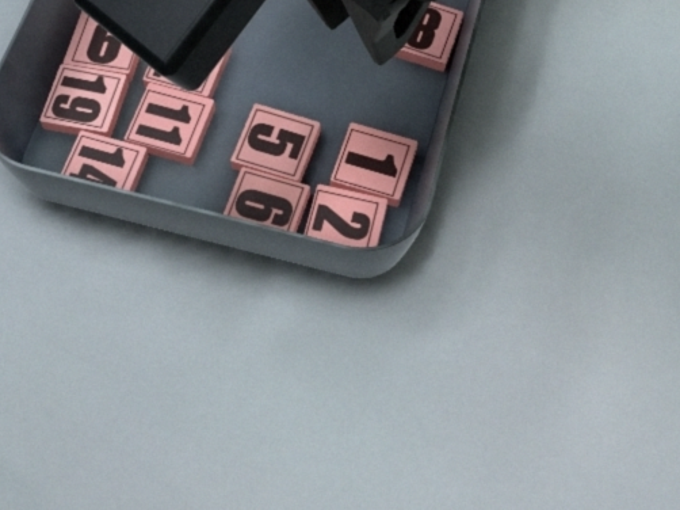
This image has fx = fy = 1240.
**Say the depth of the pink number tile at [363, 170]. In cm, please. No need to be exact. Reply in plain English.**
Roughly 52 cm.

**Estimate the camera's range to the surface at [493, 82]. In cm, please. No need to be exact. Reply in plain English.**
About 56 cm.

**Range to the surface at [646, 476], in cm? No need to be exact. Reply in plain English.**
Approximately 48 cm.

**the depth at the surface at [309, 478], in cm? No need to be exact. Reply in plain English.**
Roughly 47 cm.

